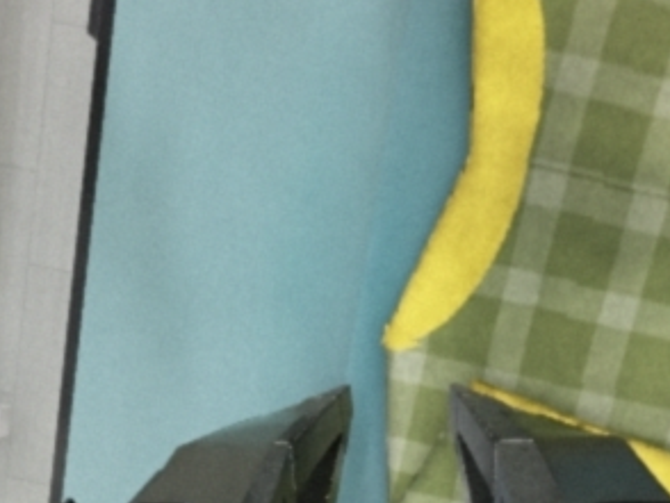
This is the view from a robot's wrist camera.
10 centimeters — is the spot at pixel 254,205 closer than that to the camera? Answer yes or no. no
Is the spot at pixel 646,267 at a shallower depth than the spot at pixel 454,12? Answer yes or no. yes
depth of the spot at pixel 299,165
No need to be exact. around 20 centimeters
What's the length of the vector from the spot at pixel 92,315 to the spot at pixel 655,171? No need to be exact. around 25 centimeters
What distance separates the spot at pixel 495,73 from the camera? No need to be exact. around 19 centimeters
